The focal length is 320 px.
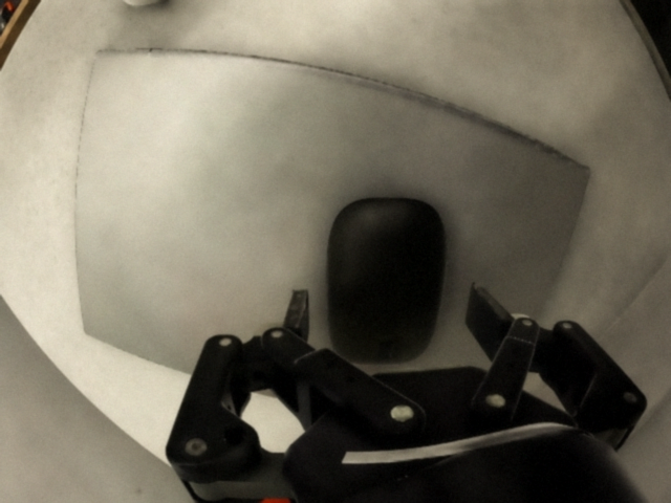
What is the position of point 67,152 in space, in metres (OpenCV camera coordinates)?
(-0.219, -0.081, 0.190)

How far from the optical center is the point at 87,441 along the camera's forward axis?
0.273 meters

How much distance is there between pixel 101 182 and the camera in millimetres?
176

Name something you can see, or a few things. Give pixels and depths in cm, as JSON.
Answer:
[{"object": "black rounded block", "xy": [372, 320], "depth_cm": 17.2}]

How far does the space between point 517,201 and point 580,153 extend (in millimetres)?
86

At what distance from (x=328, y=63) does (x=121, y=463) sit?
498 mm

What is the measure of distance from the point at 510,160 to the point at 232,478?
205 mm

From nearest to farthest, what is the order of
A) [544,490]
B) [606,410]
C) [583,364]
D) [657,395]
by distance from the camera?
[544,490] < [606,410] < [583,364] < [657,395]

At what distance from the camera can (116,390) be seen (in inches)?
10.18

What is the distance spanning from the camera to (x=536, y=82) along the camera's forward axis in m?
0.176

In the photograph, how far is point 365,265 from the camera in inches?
6.37

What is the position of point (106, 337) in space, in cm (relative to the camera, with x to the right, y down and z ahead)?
(-19.1, 7.2, 21.4)

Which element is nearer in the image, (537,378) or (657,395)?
(657,395)

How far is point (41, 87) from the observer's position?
170 millimetres

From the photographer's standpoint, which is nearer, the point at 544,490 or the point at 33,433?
the point at 544,490

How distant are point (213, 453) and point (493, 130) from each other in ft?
0.659

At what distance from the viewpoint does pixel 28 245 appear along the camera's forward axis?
21.3 centimetres

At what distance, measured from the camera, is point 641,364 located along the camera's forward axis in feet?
0.594
